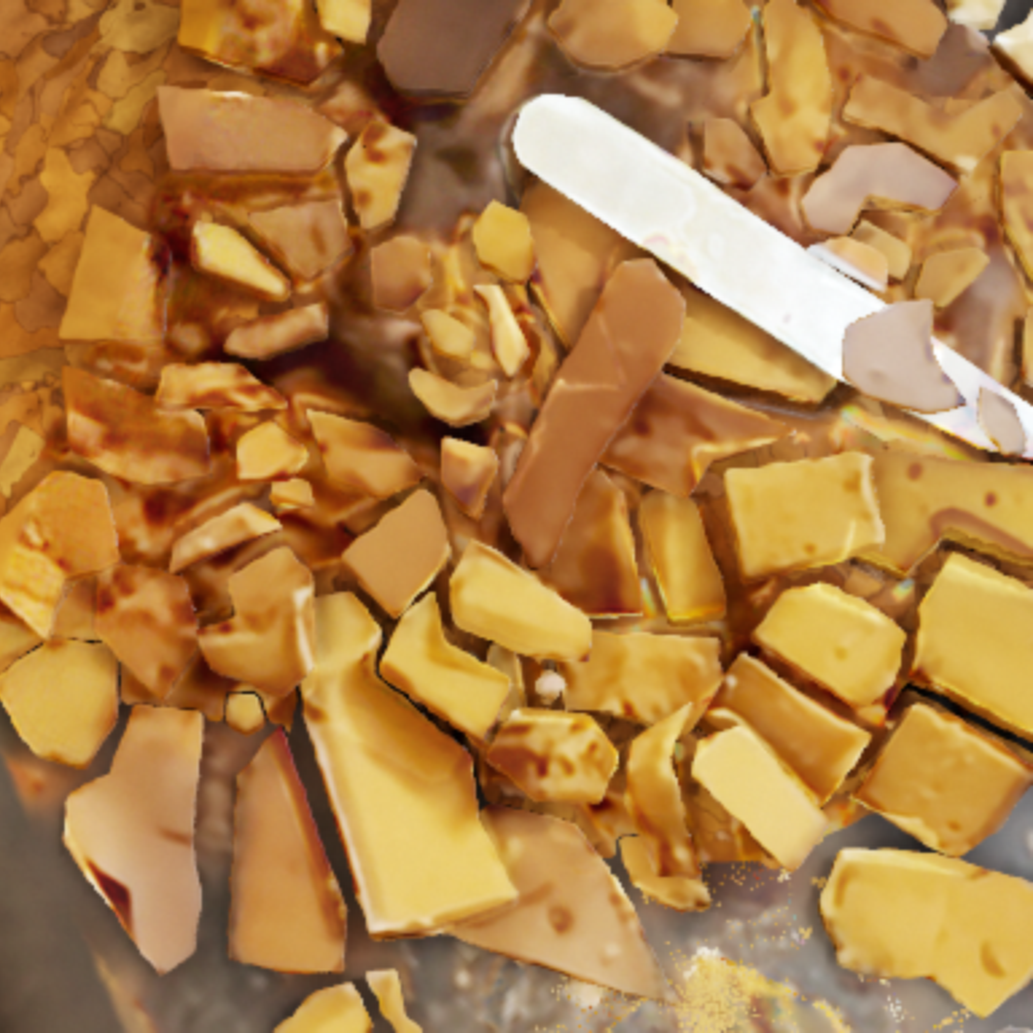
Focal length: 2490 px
<question>Find the true width of the flat brown bar located at (x=641, y=348).
1: 1.1 inches
2: 0.5 inches</question>
<answer>1</answer>
<question>Find the true width of the small golden-brown block located at (x=835, y=657).
1: 1.3 inches
2: 2.7 inches</question>
<answer>1</answer>
<question>Find the true width of the golden-yellow chunk located at (x=531, y=738).
1: 0.7 inches
2: 1.3 inches</question>
<answer>2</answer>
